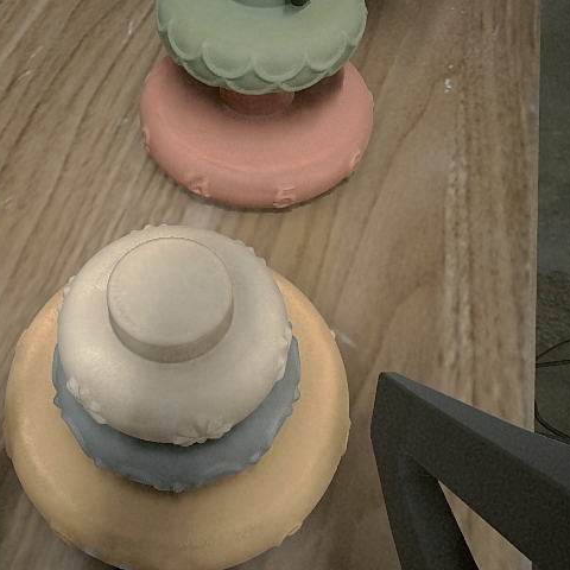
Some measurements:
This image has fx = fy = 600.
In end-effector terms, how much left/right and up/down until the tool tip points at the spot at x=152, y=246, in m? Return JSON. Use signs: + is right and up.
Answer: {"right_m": -0.003, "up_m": 0.019}
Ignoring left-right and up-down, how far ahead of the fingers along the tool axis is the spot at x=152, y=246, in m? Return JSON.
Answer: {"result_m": 0.028}
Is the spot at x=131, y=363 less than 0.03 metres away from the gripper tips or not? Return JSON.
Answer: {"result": true}
